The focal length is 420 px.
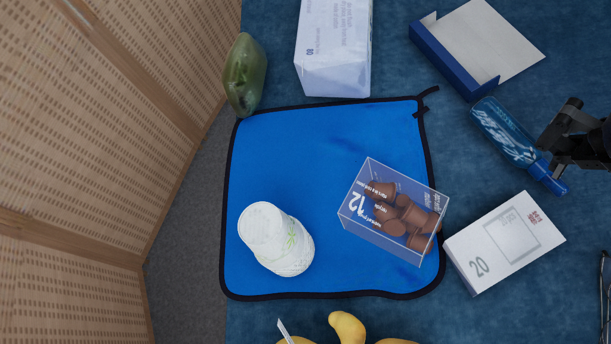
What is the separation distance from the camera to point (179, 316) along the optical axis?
136.4 cm

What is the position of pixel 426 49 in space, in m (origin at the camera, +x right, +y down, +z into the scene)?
(0.193, -0.195, 0.660)

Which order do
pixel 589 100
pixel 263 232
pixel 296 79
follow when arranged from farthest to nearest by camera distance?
1. pixel 296 79
2. pixel 589 100
3. pixel 263 232

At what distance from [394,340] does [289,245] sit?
0.525 ft

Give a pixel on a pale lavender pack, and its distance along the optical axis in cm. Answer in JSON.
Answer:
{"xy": [334, 72], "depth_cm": 60.1}

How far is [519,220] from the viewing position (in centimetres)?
52.3

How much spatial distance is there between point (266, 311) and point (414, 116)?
14.24 inches

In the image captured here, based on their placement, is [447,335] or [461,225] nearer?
[447,335]

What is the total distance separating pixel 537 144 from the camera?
0.372m

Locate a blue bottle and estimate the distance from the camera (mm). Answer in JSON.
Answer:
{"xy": [494, 125], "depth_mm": 572}

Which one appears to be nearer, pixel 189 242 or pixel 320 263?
pixel 320 263

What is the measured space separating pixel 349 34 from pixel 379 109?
127mm

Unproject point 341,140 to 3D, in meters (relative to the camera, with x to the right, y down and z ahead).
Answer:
(0.056, -0.050, 0.651)

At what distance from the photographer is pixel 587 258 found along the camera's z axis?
20.52 inches

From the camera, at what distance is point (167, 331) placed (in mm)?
1352

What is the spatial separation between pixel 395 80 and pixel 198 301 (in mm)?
1029

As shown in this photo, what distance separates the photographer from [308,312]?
1.859 ft

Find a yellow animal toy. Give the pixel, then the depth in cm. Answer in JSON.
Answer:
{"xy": [342, 325], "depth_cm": 49.1}

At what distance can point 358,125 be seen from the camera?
65.4cm

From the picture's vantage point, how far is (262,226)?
47.5 cm
